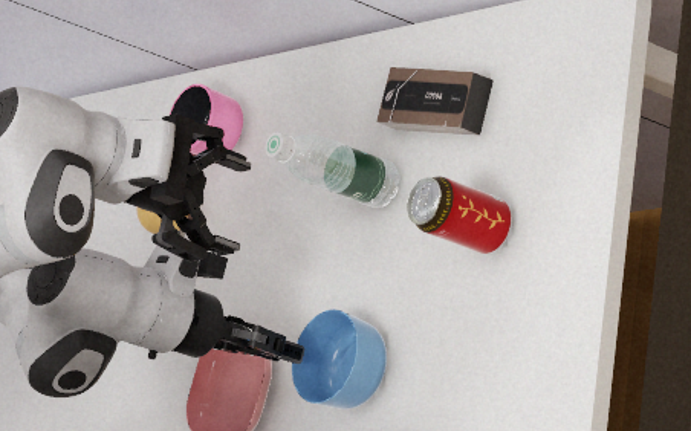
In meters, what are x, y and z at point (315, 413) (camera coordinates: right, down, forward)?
(-0.035, 0.232, 4.552)

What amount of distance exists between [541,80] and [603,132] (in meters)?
0.13

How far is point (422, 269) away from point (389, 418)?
176 mm

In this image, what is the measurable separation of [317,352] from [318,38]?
16.82 inches

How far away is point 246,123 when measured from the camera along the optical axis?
479.6 centimetres

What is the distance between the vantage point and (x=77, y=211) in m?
4.00

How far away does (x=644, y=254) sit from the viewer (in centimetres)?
530.3

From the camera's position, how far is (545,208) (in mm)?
4352

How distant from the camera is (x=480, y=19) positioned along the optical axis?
14.828 ft

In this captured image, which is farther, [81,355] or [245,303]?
[245,303]

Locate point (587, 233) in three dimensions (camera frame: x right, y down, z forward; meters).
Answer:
(0.267, 0.019, 4.289)

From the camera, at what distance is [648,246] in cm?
530.0

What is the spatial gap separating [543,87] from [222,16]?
481 millimetres

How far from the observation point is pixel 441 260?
4.46 meters

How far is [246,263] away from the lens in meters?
4.72
